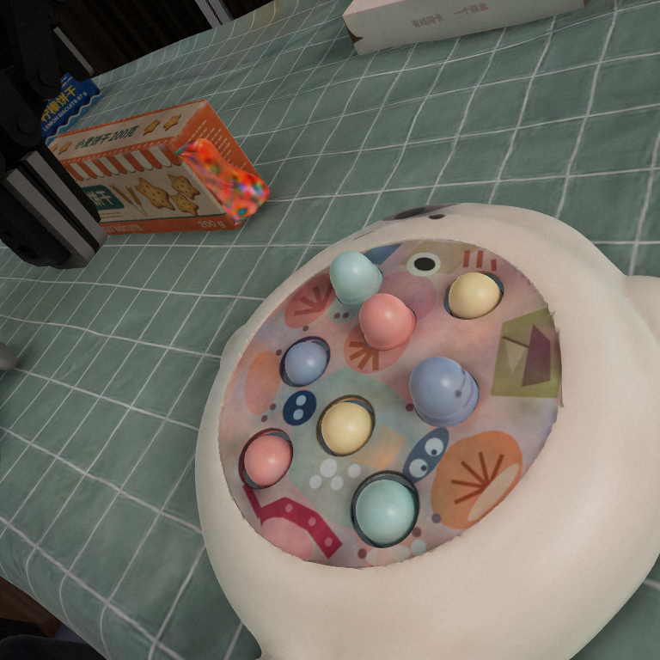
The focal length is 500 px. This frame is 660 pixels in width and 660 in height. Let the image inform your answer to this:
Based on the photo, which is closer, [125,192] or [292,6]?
[125,192]

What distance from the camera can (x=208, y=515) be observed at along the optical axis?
19.9 centimetres

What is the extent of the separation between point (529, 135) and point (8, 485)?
40.7 cm

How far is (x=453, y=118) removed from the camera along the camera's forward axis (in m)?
0.35

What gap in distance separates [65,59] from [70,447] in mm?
298

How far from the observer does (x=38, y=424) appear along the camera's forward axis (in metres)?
0.37

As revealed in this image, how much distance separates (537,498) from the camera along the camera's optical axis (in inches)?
5.66

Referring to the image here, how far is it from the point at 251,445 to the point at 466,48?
0.36 metres

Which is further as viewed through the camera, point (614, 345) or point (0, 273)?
point (0, 273)

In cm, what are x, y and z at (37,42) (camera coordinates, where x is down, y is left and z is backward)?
(-9.0, 9.2, -15.7)

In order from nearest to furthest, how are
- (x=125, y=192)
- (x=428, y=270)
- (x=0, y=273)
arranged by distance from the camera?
1. (x=428, y=270)
2. (x=125, y=192)
3. (x=0, y=273)

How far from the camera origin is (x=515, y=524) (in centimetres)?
14.3

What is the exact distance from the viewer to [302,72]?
514 mm

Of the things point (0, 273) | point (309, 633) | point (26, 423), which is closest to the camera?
point (309, 633)

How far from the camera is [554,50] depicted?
33.1 centimetres

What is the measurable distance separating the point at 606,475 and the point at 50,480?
321mm

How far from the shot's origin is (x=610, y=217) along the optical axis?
24.3 centimetres

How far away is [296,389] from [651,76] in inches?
10.50

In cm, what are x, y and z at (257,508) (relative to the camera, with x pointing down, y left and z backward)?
(6.6, 2.7, -18.6)

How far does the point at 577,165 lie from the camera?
0.27 m

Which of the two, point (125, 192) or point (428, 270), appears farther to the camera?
point (125, 192)

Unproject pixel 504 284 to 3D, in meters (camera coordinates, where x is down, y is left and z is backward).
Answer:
(-0.017, -0.067, -0.191)

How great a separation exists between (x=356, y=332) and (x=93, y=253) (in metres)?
0.10
